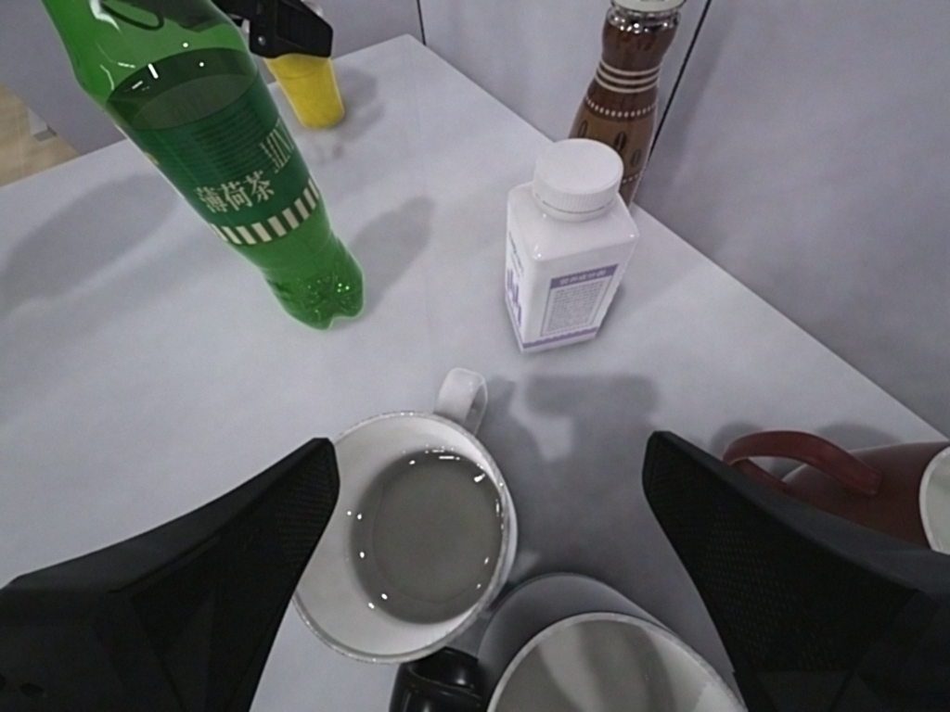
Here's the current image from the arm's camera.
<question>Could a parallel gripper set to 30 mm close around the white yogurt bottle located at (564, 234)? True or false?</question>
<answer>false</answer>
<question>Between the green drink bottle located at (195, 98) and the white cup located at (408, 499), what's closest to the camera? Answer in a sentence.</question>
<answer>The green drink bottle is nearer the lens.</answer>
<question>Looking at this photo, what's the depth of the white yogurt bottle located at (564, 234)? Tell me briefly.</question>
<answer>Roughly 172 mm from the viewpoint.</answer>
